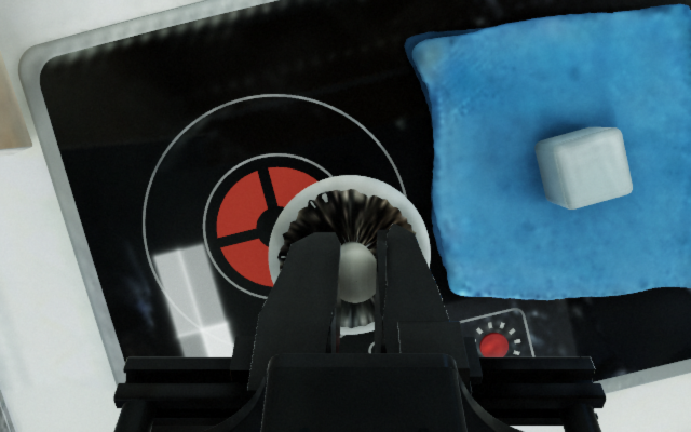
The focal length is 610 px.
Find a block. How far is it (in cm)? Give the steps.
Location: (580, 154)
Opposite edges: (542, 178), (627, 156)
Span in the image = √((627 − 542)² + (178 − 156)²) = 88 px
True span ≈ 3.1 cm
Distance from the camera = focal length × true span ÷ span in the image = 610 × 3.1 ÷ 88 = 21.5 cm
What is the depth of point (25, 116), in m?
0.244
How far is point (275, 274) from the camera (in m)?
0.170
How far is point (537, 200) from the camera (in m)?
0.239
